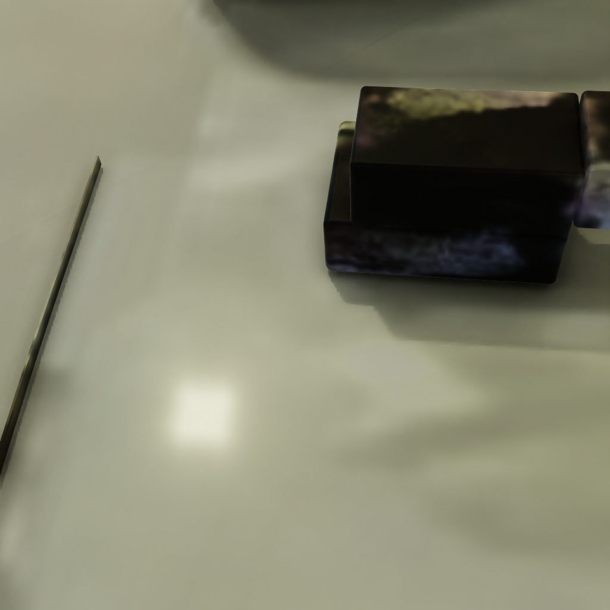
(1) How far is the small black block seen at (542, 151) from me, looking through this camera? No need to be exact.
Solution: approx. 27 centimeters
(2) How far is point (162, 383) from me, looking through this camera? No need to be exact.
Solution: approx. 29 centimeters
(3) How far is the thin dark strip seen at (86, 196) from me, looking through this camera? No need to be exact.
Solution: approx. 34 centimeters
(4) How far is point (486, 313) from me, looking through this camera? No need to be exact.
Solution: approx. 30 centimeters
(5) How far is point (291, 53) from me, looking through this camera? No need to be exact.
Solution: approx. 40 centimeters
